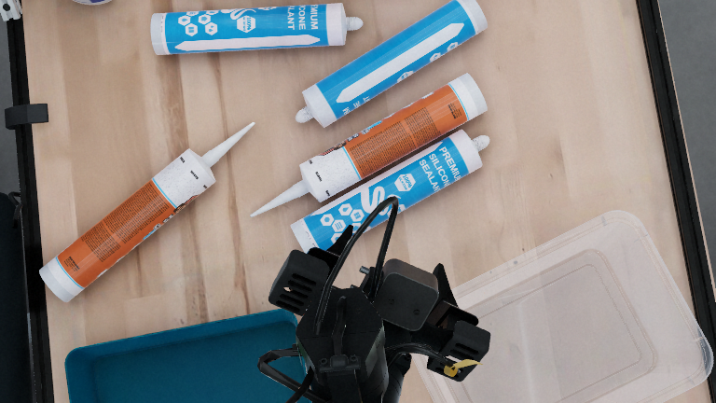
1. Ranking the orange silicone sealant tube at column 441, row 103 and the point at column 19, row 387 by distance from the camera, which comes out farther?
point at column 19, row 387
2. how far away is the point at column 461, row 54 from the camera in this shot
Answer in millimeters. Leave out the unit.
1213
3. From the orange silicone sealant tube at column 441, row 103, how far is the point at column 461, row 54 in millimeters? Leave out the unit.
88
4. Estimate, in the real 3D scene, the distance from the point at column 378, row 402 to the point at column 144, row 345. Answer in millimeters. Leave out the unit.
496
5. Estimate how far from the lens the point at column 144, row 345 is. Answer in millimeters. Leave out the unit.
1166
